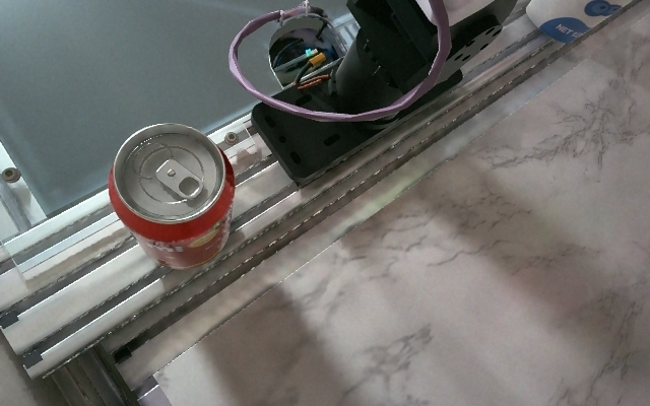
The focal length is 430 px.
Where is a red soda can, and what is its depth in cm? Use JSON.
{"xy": [188, 220], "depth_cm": 21.5}
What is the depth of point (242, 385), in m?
0.301
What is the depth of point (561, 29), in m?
0.469
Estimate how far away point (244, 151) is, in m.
0.356
